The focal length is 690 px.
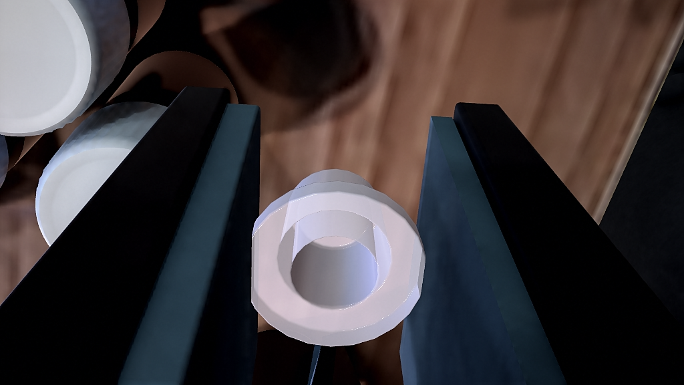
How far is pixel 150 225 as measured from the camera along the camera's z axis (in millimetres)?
41

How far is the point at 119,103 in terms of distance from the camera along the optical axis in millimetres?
113

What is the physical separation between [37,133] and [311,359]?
97 mm

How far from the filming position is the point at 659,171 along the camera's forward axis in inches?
16.86

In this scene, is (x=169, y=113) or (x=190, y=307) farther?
(x=169, y=113)

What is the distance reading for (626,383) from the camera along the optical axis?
0.102 ft

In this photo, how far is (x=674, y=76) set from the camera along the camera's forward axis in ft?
1.560

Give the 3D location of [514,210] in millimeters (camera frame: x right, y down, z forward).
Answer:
(11, 1, 46)

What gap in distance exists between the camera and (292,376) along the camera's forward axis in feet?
0.537

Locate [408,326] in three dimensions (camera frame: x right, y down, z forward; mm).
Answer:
(7, 14, 71)

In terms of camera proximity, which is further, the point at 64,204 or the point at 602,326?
the point at 64,204

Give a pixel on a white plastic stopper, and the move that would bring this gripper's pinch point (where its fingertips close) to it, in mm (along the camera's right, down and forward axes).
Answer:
(343,270), offset (1, 3, 0)

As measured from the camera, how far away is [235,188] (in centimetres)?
4.8

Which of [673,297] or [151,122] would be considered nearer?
[151,122]

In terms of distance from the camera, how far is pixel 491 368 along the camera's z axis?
0.039 m

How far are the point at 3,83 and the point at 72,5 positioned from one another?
0.015 metres

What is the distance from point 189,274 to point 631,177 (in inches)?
17.89
